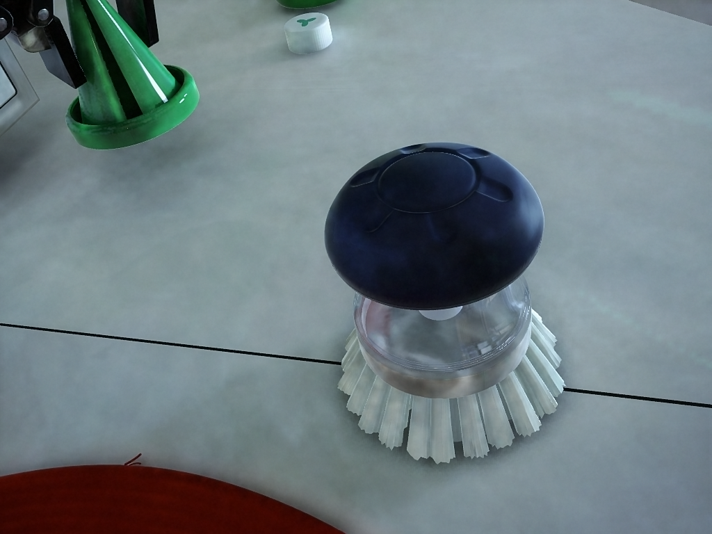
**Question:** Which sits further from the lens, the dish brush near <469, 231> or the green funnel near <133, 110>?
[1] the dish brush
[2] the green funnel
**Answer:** 2

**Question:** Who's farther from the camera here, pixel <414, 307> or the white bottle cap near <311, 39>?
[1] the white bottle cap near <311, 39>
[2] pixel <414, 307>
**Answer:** 1

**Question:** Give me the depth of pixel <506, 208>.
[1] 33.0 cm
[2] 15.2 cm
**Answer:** 2

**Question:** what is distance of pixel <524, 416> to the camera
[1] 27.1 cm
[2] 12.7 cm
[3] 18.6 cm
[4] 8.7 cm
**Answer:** 3

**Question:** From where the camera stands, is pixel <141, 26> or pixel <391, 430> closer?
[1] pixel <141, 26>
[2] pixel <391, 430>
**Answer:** 2

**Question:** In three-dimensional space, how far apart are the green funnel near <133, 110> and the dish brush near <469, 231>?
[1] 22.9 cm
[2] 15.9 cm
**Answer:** 1

